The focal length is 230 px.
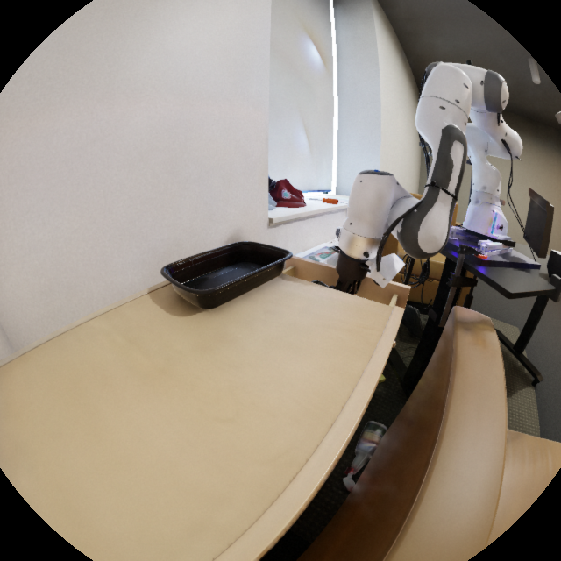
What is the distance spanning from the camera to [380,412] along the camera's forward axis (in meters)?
0.870

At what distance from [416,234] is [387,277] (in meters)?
0.107

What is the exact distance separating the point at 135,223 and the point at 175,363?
33.8 centimetres

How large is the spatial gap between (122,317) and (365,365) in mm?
343

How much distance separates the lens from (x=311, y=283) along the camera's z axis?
16.15 inches

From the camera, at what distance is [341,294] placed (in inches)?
14.65

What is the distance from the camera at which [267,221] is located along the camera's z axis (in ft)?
2.438

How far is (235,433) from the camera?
0.158 meters

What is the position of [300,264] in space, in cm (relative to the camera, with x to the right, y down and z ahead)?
(6.0, -5.0, 70.9)

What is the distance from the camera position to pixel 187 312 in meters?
0.320

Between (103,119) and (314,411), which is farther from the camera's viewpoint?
(103,119)

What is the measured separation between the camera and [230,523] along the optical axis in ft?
0.289

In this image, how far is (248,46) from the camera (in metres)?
0.430

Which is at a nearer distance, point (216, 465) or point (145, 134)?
point (216, 465)

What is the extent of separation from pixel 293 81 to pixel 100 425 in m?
1.694

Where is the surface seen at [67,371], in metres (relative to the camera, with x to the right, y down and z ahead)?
(-0.259, 0.111, 0.183)
